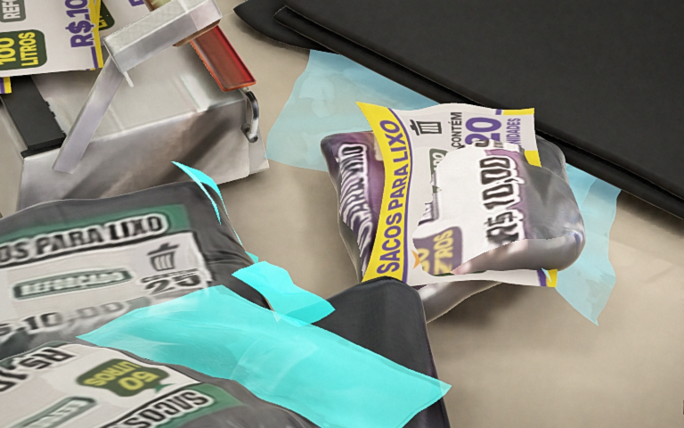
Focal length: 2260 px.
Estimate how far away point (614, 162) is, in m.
1.216
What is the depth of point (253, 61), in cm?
132.2
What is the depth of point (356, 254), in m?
1.147
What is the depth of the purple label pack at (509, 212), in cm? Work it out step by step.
Actual span ≈ 9.3 cm
Endpoints: (441, 191), (609, 243)
Apparent span = √((609 − 441)² + (243 − 191)²) = 176 px
Distance = focal length × actual span / apparent span = 2260 × 9.3 / 176 = 119.4 cm
